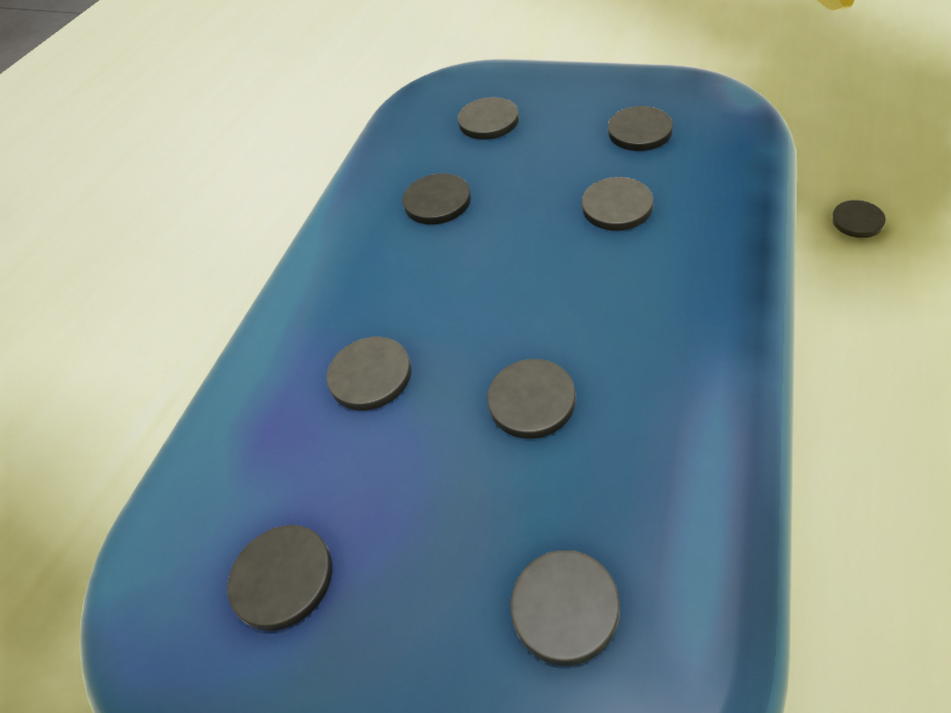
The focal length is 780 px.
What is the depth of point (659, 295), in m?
0.187
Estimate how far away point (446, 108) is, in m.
0.253
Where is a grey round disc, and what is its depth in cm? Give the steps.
Pixel: (583, 604)
Endpoints: (565, 550), (565, 665)
Size in the image = 665 - 550 = 115 px
Real size ≈ 1.9 cm
Depth = focal length * real size / size in the image = 780 * 1.9 / 115 = 12.9 cm
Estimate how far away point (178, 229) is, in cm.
34.3
